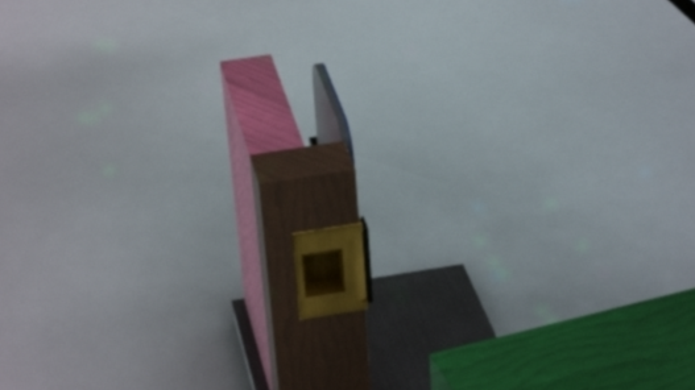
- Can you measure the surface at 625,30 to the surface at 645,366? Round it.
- 0.52 metres
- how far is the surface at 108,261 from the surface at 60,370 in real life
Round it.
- 0.09 metres
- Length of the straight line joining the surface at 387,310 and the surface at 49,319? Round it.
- 0.16 metres
